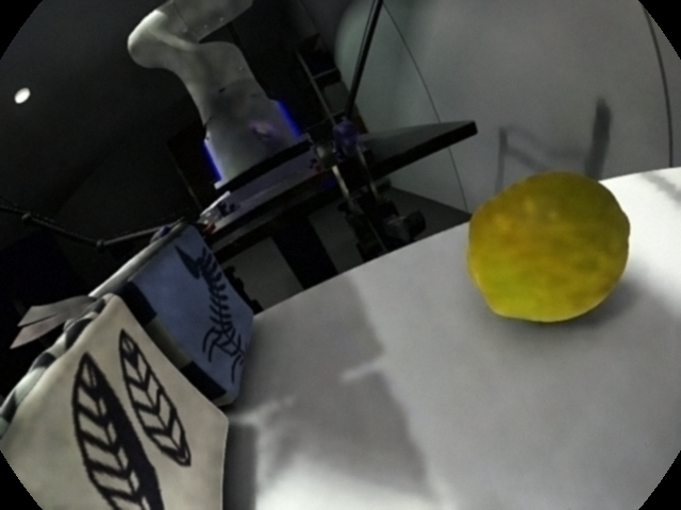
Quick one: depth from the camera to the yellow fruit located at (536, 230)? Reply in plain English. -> Maybe 0.056 m.
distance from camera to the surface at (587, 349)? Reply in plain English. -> Roughly 0.061 m from the viewpoint.
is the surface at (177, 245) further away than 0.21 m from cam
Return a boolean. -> False
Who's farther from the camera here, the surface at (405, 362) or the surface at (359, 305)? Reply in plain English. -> The surface at (359, 305) is deeper.
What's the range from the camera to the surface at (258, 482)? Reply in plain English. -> 0.073 m from the camera.
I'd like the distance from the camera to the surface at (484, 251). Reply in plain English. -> The depth is 0.070 m.
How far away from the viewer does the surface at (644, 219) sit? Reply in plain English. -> About 0.078 m from the camera.
